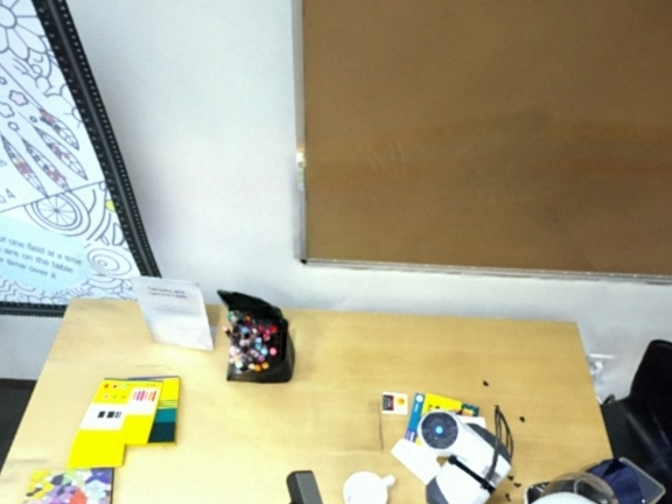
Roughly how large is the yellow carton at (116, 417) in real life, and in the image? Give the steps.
Physical size ≈ 23.5 cm
Edges: (103, 466), (128, 379)
Size in the image = sqrt((128 - 103)^2 + (466 - 379)^2) = 91 px
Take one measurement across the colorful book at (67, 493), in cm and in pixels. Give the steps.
Physical size ≈ 20.4 cm
Edges: (25, 496), (113, 490)
Size in the image = sqrt((113 - 25)^2 + (496 - 490)^2) = 88 px
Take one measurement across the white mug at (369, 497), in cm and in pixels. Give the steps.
Physical size ≈ 9.5 cm
Edges: (344, 494), (385, 499)
Size in the image = sqrt((385 - 344)^2 + (499 - 494)^2) = 41 px
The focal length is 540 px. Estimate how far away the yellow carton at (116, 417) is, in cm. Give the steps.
Distance from the camera = focal length * physical size / size in the image = 540 * 23.5 / 91 = 139.5 cm
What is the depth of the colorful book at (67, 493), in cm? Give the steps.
Distance from the camera = focal length * physical size / size in the image = 540 * 20.4 / 88 = 125.2 cm
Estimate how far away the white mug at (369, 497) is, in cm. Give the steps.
Distance from the camera = focal length * physical size / size in the image = 540 * 9.5 / 41 = 125.1 cm
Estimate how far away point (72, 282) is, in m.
1.643
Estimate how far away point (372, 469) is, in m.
1.321
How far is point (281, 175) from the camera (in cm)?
126.0
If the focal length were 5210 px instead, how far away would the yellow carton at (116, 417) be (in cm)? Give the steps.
Distance from the camera = focal length * physical size / size in the image = 5210 * 23.5 / 91 = 1345.4 cm
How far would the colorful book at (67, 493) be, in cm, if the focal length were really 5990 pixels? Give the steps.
Distance from the camera = focal length * physical size / size in the image = 5990 * 20.4 / 88 = 1388.6 cm
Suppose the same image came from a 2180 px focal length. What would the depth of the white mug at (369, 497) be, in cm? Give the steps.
Distance from the camera = focal length * physical size / size in the image = 2180 * 9.5 / 41 = 505.1 cm
